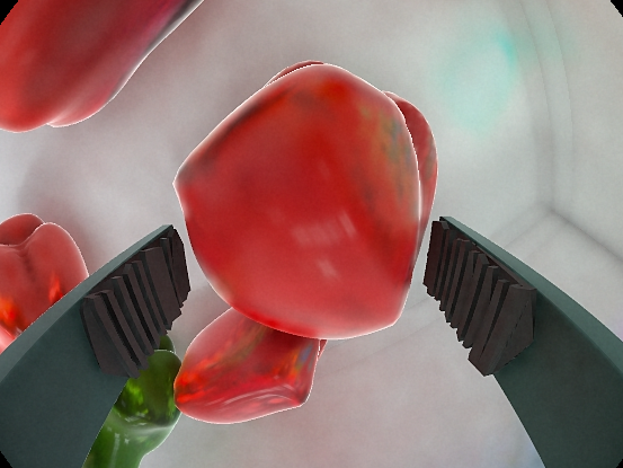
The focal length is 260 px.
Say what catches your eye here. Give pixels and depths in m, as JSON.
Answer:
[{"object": "red bell pepper", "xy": [350, 173], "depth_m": 0.043}]

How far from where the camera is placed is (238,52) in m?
0.082

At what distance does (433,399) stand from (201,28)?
20.7 centimetres

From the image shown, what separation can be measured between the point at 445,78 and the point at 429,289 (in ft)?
0.317

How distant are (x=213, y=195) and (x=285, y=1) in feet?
0.289

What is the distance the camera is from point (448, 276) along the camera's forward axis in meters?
0.064

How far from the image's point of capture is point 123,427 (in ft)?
0.322

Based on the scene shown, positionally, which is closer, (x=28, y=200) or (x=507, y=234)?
(x=28, y=200)

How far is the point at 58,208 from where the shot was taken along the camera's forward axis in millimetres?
95

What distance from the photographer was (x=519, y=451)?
63mm

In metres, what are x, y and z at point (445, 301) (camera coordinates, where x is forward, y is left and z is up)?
(0.066, -0.038, -0.019)

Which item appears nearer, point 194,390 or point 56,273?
point 56,273

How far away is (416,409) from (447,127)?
14.9 cm

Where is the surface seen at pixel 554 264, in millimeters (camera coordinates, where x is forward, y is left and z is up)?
(121, -164, -20)

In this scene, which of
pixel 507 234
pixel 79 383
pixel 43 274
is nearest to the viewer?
pixel 79 383

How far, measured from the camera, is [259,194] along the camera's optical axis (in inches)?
1.74

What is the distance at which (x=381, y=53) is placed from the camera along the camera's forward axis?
0.089 meters

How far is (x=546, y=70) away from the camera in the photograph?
0.086 meters
